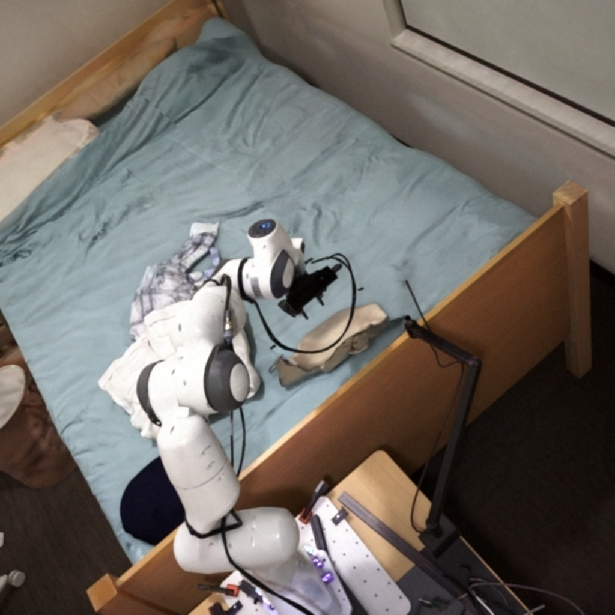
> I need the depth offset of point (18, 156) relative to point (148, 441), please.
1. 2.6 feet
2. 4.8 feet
1. 2.6 feet
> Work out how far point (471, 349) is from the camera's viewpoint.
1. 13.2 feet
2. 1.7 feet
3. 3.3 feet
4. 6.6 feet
4. 6.6 feet
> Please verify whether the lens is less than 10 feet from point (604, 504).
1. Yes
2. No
1. Yes
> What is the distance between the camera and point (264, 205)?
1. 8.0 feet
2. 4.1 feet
1. 8.0 feet
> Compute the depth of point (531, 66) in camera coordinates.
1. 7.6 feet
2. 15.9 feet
1. 7.6 feet
